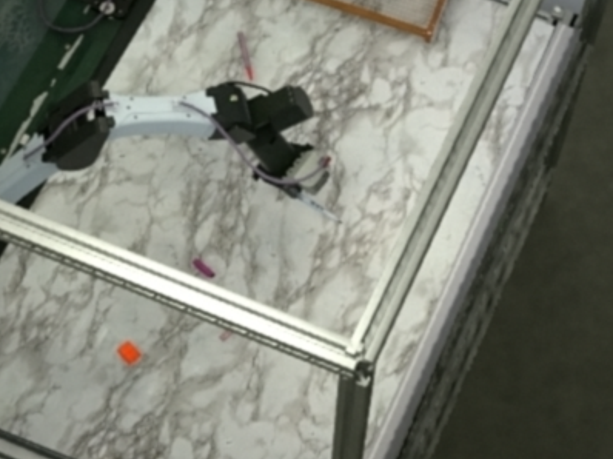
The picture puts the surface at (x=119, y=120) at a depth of 2.5 meters.
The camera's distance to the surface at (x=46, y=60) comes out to 2.9 meters.
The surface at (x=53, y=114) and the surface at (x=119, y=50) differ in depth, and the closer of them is the surface at (x=53, y=114).
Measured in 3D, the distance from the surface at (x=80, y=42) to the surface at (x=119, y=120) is 0.5 meters.
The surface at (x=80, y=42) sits 3.0 meters from the camera.
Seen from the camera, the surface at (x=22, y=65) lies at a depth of 2.9 meters.
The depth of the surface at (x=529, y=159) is 3.0 meters.
